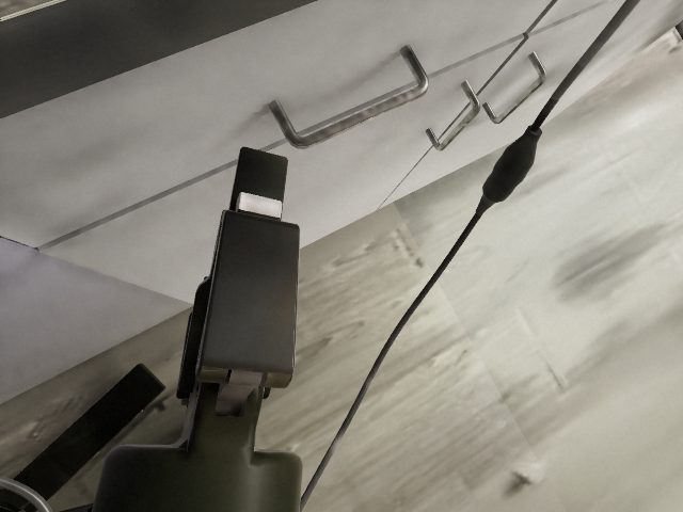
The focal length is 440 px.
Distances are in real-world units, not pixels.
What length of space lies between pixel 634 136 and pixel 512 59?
1005 millimetres

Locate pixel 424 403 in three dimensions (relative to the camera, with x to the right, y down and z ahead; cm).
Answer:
(18.5, 33.0, 97.6)

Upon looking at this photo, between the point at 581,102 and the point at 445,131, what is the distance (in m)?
0.836

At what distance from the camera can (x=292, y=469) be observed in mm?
161

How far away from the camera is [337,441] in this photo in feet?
1.852

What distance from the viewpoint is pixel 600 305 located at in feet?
3.555

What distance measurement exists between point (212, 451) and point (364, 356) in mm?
851

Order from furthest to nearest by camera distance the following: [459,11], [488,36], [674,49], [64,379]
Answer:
1. [674,49]
2. [64,379]
3. [488,36]
4. [459,11]

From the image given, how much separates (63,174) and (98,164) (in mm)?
17

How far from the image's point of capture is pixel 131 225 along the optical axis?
12.95 inches

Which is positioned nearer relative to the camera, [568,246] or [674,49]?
[568,246]

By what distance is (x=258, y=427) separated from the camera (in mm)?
914

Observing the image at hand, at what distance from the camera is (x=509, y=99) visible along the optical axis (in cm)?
57.5

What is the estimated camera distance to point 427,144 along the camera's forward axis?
1.913 ft

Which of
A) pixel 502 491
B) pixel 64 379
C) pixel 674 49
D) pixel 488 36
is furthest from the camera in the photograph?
pixel 674 49

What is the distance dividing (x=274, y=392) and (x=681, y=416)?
3.241 ft

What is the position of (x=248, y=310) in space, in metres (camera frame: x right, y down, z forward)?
(-0.028, 0.017, 0.133)

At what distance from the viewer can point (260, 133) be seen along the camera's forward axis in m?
0.300

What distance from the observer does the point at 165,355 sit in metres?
0.910

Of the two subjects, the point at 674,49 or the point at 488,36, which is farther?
the point at 674,49

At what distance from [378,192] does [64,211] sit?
53.2 cm

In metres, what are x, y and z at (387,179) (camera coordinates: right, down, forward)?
(0.072, -0.118, 0.673)

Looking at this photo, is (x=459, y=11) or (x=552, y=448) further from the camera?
(x=552, y=448)
